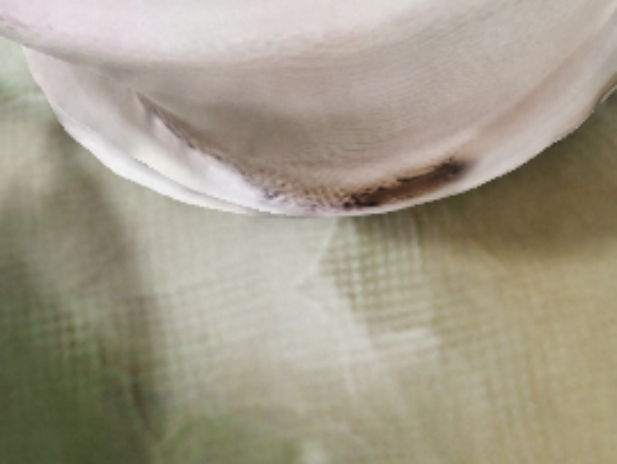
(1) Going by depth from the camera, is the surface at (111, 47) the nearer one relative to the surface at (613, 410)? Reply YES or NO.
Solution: YES
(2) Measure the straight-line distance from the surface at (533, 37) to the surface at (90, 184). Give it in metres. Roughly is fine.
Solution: about 0.11 m
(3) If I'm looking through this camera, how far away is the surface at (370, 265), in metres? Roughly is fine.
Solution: about 0.18 m
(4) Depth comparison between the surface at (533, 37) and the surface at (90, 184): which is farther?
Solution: the surface at (90, 184)
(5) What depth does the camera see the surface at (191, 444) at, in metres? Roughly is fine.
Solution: about 0.17 m
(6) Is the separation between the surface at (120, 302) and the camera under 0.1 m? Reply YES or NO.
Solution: NO
